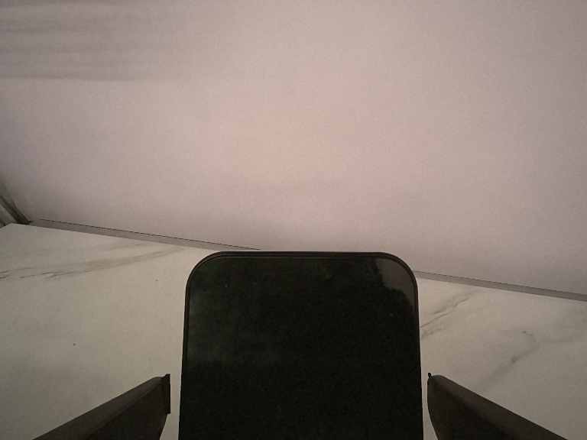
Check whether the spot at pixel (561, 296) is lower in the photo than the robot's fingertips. No
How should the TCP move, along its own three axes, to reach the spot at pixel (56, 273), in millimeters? 294 to the left; 23 down; 188 forward
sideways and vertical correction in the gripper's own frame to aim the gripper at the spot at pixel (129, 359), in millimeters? 147 to the left; 74 down
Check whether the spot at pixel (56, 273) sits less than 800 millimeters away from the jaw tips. Yes
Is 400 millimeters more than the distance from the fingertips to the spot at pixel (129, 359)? Yes
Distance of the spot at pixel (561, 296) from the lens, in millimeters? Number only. 262
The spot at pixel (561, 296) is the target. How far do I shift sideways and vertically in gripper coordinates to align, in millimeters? 328 to the right; 50 down
